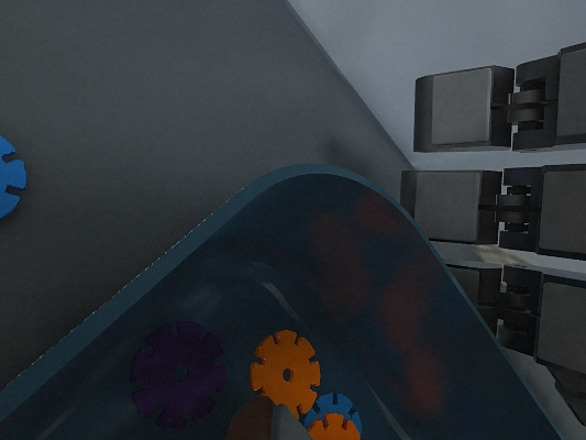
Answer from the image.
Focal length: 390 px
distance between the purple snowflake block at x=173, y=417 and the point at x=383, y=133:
19.3 centimetres
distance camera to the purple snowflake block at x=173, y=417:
11.7 centimetres
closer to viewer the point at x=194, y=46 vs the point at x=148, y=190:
the point at x=148, y=190
